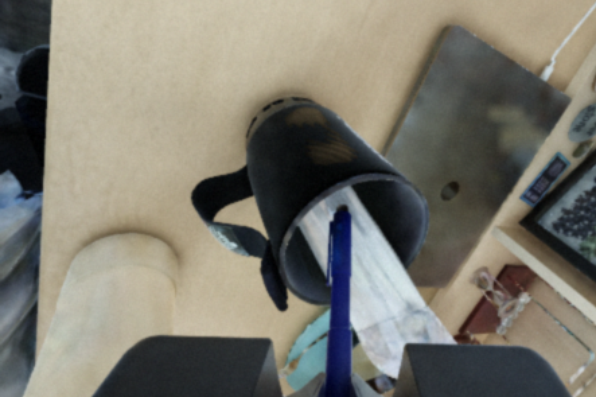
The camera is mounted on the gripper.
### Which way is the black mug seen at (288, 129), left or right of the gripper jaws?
The black mug seen at (288, 129)? left.

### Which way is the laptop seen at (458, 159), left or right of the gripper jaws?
The laptop seen at (458, 159)? right.

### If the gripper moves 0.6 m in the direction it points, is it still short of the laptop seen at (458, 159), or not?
no

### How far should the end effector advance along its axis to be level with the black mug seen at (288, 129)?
138 mm from the fingertips.

